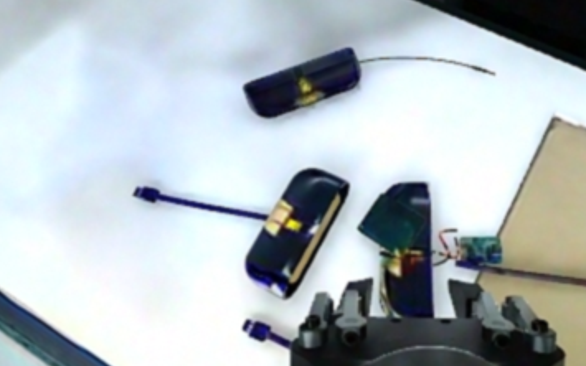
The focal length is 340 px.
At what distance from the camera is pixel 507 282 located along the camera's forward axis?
0.659 feet

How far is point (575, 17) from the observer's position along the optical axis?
0.883 feet

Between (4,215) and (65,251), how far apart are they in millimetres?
66

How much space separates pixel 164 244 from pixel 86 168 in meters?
0.101

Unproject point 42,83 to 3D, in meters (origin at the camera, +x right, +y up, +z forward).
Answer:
(-0.209, 0.087, 0.390)

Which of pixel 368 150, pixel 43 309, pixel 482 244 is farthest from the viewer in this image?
pixel 43 309

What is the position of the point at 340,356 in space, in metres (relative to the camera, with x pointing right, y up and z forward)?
(0.017, -0.056, 0.103)

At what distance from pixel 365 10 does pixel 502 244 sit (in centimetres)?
25.0

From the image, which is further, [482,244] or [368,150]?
[368,150]

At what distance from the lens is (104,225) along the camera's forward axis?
31.6 centimetres

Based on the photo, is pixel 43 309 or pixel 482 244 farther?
pixel 43 309

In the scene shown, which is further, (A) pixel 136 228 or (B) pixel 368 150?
(A) pixel 136 228

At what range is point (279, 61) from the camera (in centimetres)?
32.8

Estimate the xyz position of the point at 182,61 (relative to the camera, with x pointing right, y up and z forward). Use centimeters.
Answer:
(-8.7, 10.9, 35.7)

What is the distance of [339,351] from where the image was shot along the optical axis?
4.18 inches

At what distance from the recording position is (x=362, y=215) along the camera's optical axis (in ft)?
0.836

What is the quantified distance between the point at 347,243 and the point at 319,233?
0.024 meters

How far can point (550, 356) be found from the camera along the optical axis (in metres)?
0.084

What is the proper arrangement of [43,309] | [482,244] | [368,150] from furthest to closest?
[43,309], [368,150], [482,244]

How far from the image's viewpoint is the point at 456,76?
0.892ft

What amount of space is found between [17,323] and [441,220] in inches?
12.67

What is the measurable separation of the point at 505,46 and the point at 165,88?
1.010 ft

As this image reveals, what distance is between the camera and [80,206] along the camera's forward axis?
32.9 cm
